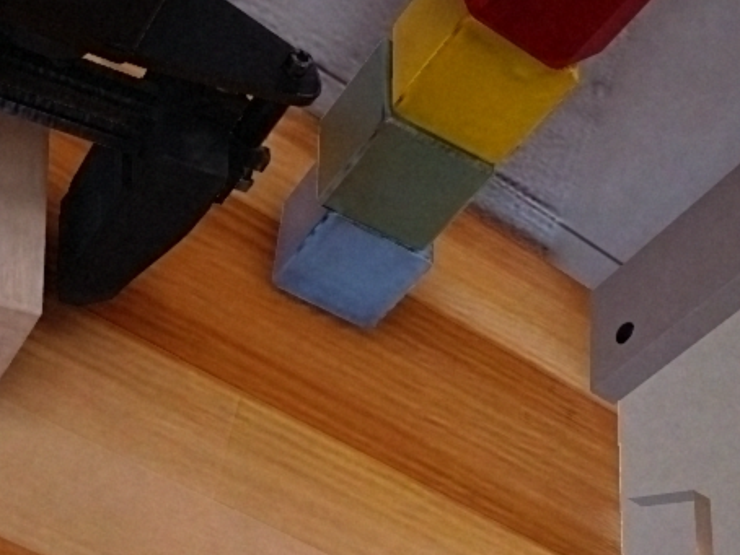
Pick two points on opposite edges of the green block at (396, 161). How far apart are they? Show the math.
Real size ≈ 4.0 cm
Opposite edges: (334, 102), (456, 218)
Size in the image = √((456 − 334)² + (218 − 102)²) = 168 px
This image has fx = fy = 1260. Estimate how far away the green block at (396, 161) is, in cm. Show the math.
Depth = focal length × real size / size in the image = 1260 × 4.0 / 168 = 30.0 cm
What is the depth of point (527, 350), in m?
0.352
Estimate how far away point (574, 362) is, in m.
0.361
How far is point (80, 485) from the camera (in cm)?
25.1
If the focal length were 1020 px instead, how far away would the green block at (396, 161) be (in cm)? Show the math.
Depth = focal length × real size / size in the image = 1020 × 4.0 / 168 = 24.3 cm
